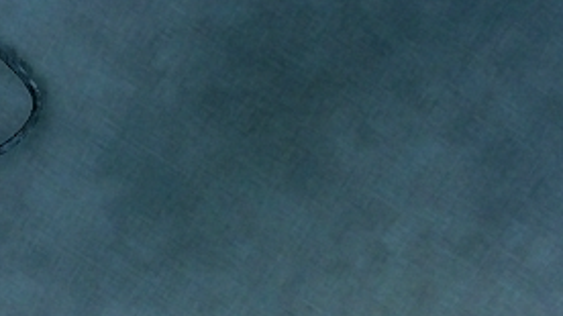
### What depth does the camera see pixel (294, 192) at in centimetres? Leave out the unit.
22.9

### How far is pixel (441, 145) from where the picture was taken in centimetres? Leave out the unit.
22.2

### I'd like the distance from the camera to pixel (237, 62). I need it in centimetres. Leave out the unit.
23.2

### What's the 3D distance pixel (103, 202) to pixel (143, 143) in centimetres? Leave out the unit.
2.7

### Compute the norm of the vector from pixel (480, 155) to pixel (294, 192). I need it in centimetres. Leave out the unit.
6.9

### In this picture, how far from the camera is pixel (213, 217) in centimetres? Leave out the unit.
23.2

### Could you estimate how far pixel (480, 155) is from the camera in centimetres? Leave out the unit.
22.1

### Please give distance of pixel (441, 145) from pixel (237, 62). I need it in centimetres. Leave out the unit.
8.0

